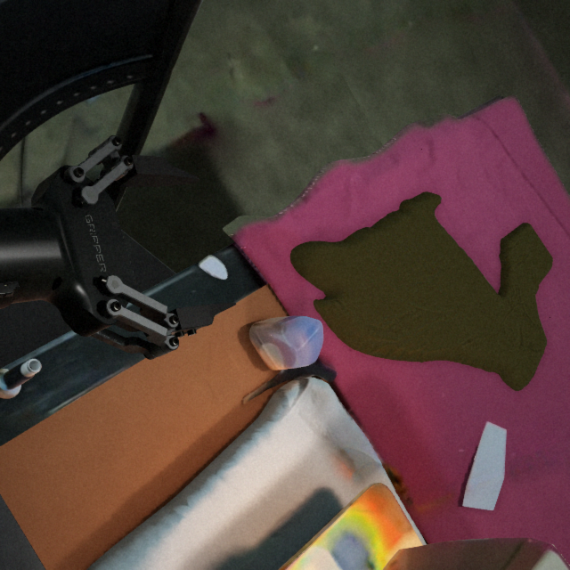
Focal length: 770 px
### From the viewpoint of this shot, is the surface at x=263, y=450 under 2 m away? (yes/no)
Yes.

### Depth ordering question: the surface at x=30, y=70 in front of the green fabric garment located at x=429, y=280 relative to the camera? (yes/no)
Yes.

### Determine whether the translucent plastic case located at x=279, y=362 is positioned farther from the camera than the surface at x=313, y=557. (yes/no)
Yes.

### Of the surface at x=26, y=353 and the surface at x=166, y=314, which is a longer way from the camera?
surface at x=26, y=353

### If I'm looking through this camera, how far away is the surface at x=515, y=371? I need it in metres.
0.966

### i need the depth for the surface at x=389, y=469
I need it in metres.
0.832

